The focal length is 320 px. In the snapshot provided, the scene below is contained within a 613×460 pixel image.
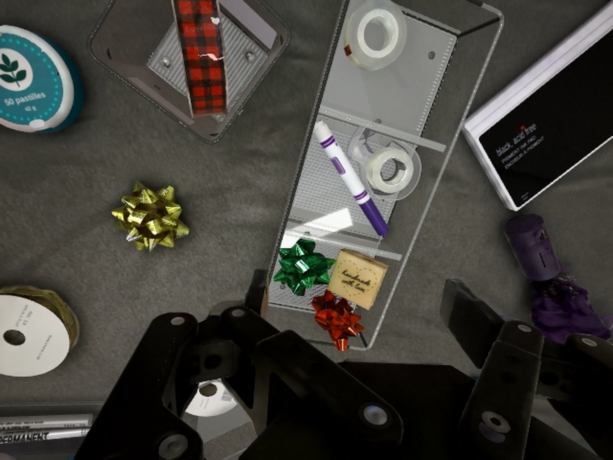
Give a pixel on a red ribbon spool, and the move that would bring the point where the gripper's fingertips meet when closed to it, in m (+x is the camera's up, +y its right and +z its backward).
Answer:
(205, 55), offset (0.135, -0.087, -0.029)

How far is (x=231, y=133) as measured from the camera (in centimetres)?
30.8

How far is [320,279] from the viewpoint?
1.133 ft

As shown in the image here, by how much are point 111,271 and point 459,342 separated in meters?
0.335

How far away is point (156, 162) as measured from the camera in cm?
30.6

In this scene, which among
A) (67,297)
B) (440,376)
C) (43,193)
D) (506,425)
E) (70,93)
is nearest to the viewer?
(506,425)

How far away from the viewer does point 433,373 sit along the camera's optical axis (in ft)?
0.295

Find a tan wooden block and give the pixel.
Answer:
(351,267)

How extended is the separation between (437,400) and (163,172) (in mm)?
303

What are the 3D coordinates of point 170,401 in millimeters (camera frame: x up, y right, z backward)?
(-44, -35, -83)

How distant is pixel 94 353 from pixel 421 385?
0.405 m

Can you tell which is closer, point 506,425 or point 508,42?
point 506,425

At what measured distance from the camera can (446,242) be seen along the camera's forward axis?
38.6 centimetres

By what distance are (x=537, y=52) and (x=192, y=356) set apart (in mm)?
413

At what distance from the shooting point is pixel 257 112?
0.305 metres

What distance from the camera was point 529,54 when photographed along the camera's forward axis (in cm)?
32.3

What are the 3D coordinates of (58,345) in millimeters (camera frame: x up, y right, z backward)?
(-120, -258, -333)

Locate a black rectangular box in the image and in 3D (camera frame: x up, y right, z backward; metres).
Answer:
(576,92), at (0.140, 0.274, -0.325)

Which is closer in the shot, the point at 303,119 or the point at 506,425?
the point at 506,425

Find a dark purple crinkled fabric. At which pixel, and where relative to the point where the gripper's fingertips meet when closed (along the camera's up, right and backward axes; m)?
(529, 233), offset (0.023, 0.218, -0.179)

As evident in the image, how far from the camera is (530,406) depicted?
2.90 inches
